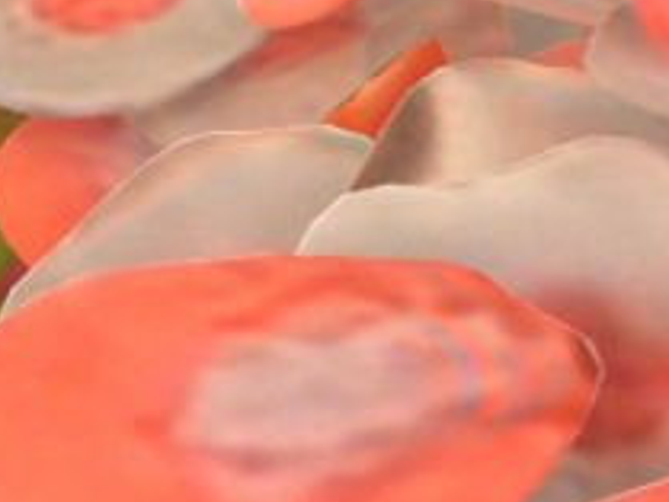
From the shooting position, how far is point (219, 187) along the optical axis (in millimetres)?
341

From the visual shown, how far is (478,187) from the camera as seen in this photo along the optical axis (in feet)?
1.01

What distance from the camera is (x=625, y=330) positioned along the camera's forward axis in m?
0.30

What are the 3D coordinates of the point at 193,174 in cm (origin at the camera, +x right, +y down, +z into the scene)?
(-2.0, -1.1, 34.3)

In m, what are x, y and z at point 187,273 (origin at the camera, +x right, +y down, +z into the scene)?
(-0.018, 0.003, 0.297)

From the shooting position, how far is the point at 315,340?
0.28 meters

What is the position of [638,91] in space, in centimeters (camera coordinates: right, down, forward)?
(3.9, -2.1, 30.9)

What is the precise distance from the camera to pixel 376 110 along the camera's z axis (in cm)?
35.2

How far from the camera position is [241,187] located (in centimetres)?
34.0

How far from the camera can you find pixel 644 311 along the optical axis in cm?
30.3

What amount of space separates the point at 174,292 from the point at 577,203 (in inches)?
2.12

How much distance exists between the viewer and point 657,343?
30.1cm

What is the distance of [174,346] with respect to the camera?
28.3 centimetres
